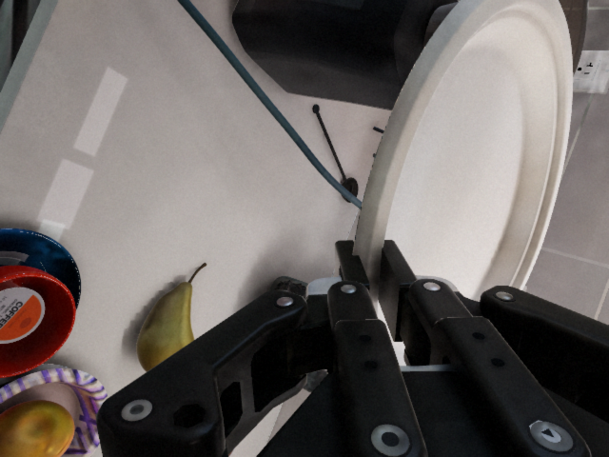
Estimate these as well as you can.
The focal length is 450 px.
What's the camera's distance to the spot at pixel (23, 249)? About 409 millimetres
Distance from the power cable at pixel (303, 147) to the spot at pixel (213, 282)? About 234 millimetres
Which is closest to the camera between the spot at pixel (293, 149) and the spot at pixel (1, 308)? The spot at pixel (1, 308)
What's nearer the camera in this picture, the spot at pixel (100, 98) or the power cable at pixel (303, 147)? The spot at pixel (100, 98)
Pick the nearer of the spot at pixel (141, 246) and the spot at pixel (213, 282). The spot at pixel (141, 246)
I'm wondering how far the spot at pixel (23, 249) is from the spot at pixel (1, 308). About 67 millimetres
Find the distance between the spot at pixel (211, 145) and the camera. About 547 millimetres
